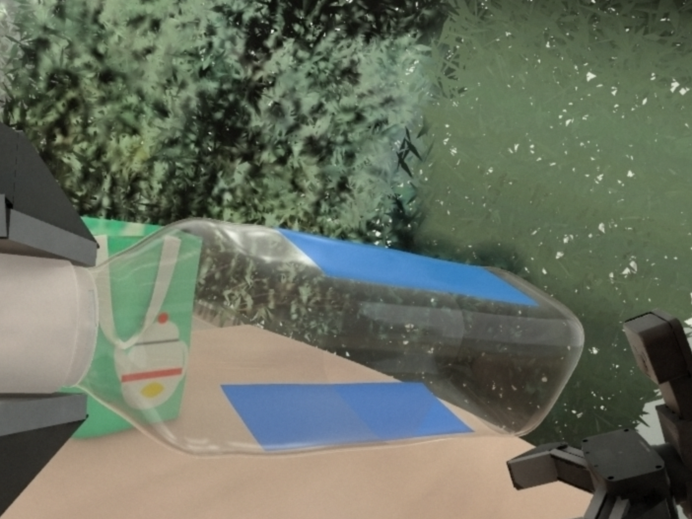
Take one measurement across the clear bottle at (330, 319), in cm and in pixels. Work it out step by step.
True span ≈ 6.7 cm
Edges: (306, 455), (345, 240)
Span in pixels = √((345 − 306)² + (455 − 240)²) = 219 px
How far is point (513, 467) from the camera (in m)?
0.556
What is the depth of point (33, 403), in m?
0.129
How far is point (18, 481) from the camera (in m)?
0.125
